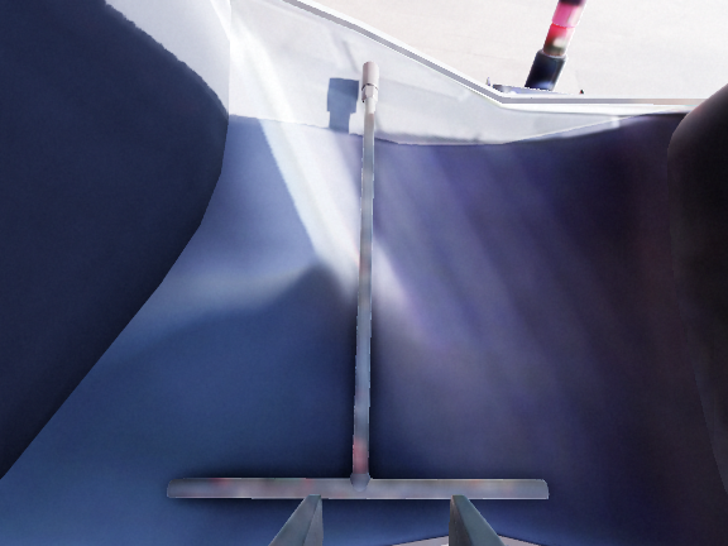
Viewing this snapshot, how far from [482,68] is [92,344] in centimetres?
107.8

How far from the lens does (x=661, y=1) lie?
4.125 feet

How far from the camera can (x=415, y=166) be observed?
0.875ft

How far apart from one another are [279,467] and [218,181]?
0.566 feet

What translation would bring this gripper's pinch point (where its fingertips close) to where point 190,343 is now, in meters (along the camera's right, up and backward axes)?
(-0.099, 0.017, -0.118)

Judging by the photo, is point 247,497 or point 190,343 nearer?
point 247,497

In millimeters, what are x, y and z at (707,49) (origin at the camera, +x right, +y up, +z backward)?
(1068, 692, -1056)

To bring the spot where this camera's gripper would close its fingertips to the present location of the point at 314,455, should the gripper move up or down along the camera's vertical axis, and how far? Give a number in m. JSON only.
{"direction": "down", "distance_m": 0.042}

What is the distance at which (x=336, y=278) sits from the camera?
0.750ft

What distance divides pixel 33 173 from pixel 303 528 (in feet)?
0.56

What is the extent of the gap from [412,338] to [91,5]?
0.751ft

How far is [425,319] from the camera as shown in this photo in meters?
0.23

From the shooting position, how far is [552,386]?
21.1cm

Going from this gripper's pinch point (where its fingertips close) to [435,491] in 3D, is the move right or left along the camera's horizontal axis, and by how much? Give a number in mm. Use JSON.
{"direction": "right", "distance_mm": 30}

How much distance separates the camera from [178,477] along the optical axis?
0.18m

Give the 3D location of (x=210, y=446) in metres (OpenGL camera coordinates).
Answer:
(-0.077, -0.089, -0.187)

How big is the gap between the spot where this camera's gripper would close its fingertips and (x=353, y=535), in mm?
128

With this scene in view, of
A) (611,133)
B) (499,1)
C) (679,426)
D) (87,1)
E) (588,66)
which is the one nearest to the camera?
(87,1)

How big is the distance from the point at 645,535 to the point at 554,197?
20.8 cm

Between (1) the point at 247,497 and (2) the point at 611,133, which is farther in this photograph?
(2) the point at 611,133

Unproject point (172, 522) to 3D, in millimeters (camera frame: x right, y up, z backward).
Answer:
(-89, -118, -174)

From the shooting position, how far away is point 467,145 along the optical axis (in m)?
0.28

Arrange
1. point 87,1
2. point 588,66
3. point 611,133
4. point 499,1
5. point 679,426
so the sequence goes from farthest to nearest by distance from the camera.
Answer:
1. point 499,1
2. point 588,66
3. point 611,133
4. point 679,426
5. point 87,1

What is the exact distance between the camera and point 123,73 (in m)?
0.18

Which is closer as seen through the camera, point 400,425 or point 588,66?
point 400,425

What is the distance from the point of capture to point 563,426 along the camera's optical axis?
7.96 inches

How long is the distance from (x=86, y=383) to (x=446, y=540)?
217 millimetres
